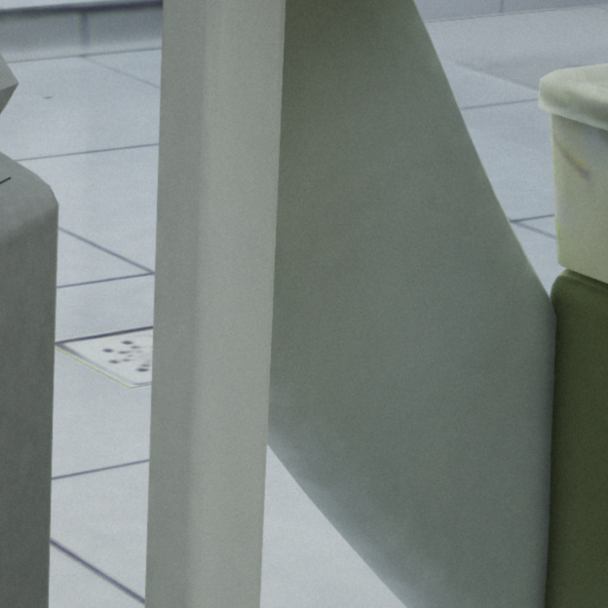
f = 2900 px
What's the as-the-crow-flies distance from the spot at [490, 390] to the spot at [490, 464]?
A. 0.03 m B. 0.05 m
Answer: A.
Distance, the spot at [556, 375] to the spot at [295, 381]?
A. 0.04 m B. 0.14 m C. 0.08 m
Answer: B.
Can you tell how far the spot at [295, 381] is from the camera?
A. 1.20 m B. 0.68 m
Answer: A.
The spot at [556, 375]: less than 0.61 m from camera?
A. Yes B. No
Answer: B.
